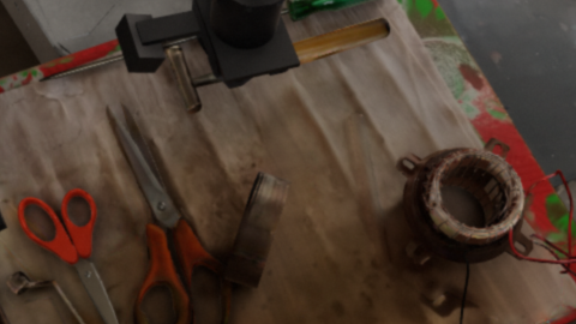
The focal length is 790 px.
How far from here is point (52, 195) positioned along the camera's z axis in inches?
28.51

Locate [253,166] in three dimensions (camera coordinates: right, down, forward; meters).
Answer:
(-0.033, 0.004, 0.757)

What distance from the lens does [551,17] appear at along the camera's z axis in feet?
4.088

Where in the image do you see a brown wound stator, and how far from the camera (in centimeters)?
(445,168), 68.2 centimeters

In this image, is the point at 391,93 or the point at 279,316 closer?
the point at 279,316

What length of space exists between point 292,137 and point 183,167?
0.110 m

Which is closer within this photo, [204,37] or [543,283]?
[204,37]

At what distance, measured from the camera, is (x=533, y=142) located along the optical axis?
3.800ft

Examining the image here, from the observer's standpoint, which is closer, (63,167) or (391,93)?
(63,167)

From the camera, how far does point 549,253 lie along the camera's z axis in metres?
0.756

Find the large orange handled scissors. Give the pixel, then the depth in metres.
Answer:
(131,150), 0.742 metres

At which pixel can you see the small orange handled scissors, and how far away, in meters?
(79, 235), 0.701 meters

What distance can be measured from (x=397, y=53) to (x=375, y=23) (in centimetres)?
5.7

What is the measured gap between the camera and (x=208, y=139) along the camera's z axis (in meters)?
0.762

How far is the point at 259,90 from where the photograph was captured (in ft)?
2.586

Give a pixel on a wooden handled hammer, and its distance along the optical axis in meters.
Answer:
[365, 29], 0.774 meters

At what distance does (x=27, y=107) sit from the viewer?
0.754 meters

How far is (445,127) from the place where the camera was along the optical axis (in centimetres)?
79.5

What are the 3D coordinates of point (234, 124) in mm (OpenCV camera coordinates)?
(-52, -37, 771)

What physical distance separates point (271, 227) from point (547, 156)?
650 millimetres

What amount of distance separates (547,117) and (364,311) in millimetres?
594
